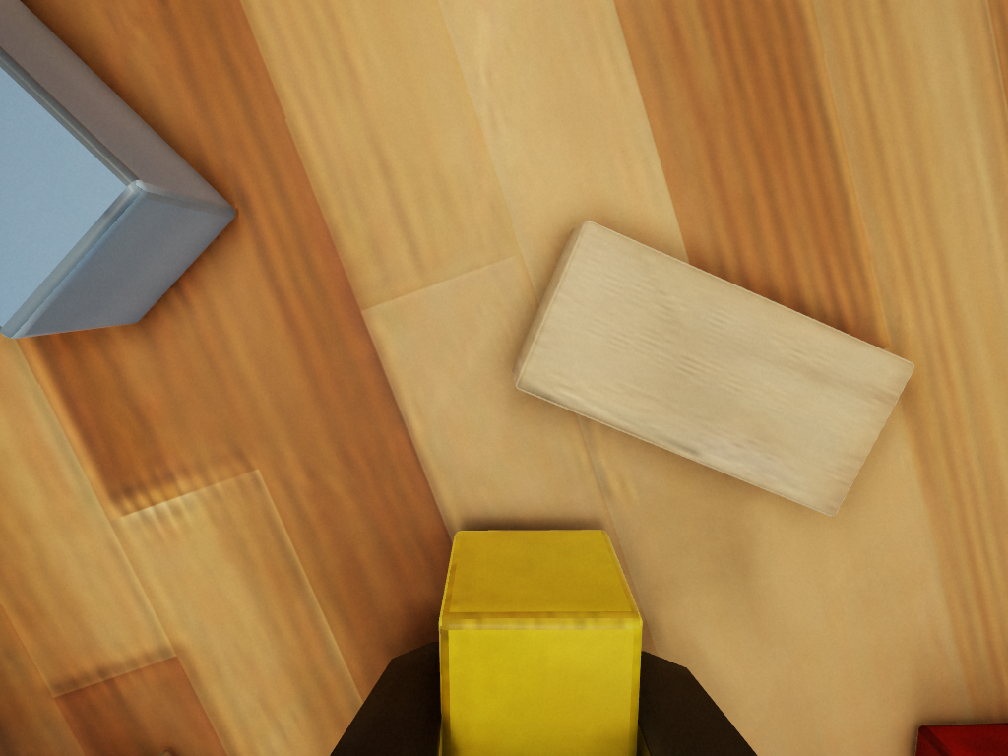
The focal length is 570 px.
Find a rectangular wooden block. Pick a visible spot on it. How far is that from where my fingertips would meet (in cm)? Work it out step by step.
Where the fingertips would meet: pixel (532, 701), depth ≈ 10.2 cm
Rectangular wooden block: pixel (780, 383), depth ≈ 9.4 cm
Ahead = object depth - fingertip depth = 9.4 - 10.2 = -0.8 cm
Right of the fingertips ≈ 4.0 cm
Down from the fingertips ≈ -5.7 cm
Distance = sqrt(ahead^2 + right^2 + down^2) = sqrt((-0.8)^2 + 4.0^2 + (-5.7)^2) = 7.0 cm
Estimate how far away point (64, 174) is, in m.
0.073
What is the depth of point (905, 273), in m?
0.106
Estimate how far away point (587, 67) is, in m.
0.099
